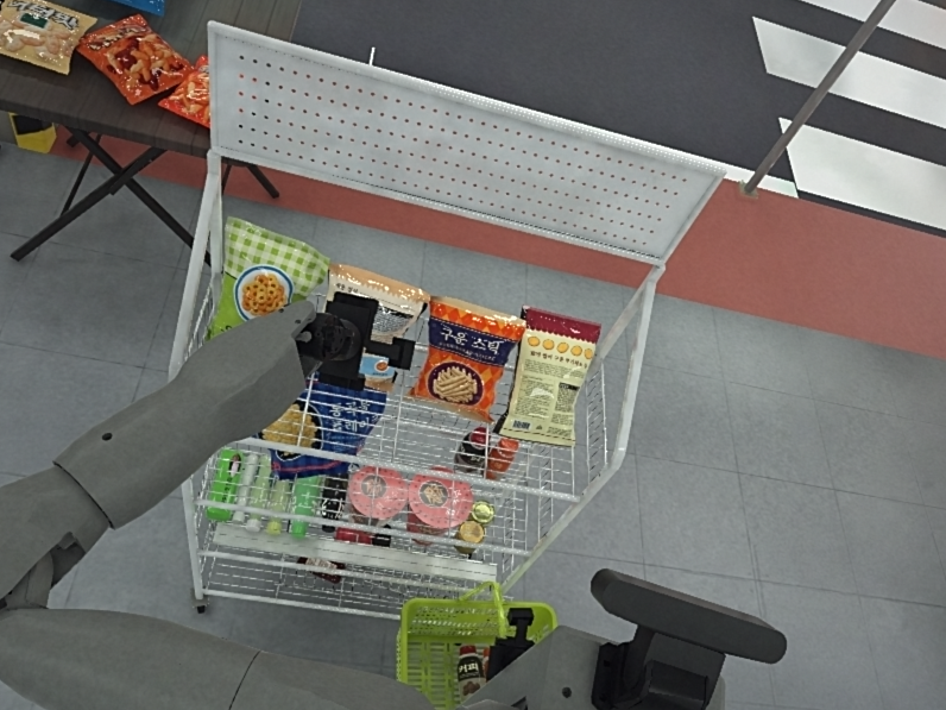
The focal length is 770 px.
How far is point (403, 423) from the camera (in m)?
1.65
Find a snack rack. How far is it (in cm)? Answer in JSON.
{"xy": [238, 39], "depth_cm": 92.4}
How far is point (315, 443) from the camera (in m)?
1.45
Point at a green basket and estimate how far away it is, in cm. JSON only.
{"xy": [543, 609], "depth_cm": 169.2}
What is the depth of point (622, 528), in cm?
242.5
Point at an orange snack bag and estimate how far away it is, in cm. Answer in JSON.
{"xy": [479, 353], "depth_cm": 130.0}
